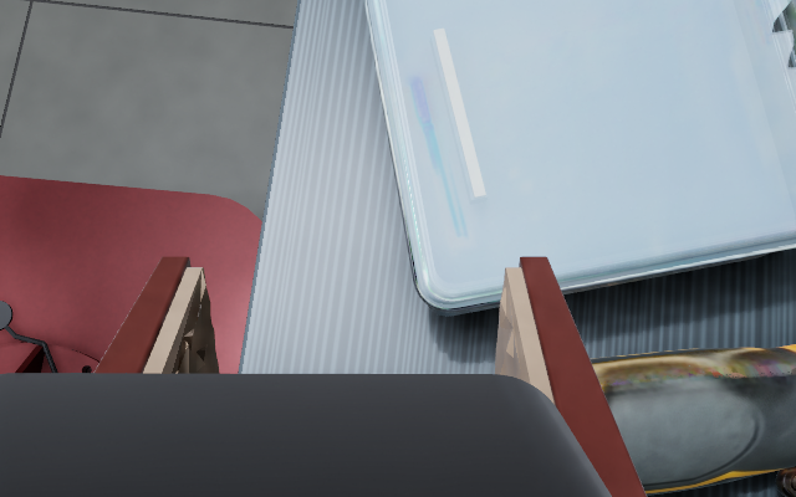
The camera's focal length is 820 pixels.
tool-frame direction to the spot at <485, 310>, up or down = down
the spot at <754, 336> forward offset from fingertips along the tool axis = 11 centimetres
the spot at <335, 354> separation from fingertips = 13 centimetres
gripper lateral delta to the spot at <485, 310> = 3 centimetres to the right
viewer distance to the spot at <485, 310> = 24 centimetres
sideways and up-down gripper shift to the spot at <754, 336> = 11 centimetres to the right; 8 centimetres down
